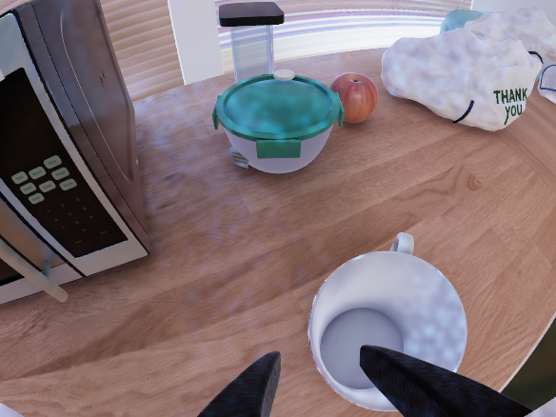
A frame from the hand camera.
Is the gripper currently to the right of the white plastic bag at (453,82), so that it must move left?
No
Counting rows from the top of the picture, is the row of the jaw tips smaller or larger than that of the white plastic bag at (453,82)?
Larger
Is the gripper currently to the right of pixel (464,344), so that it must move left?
No
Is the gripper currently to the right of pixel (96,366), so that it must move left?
Yes
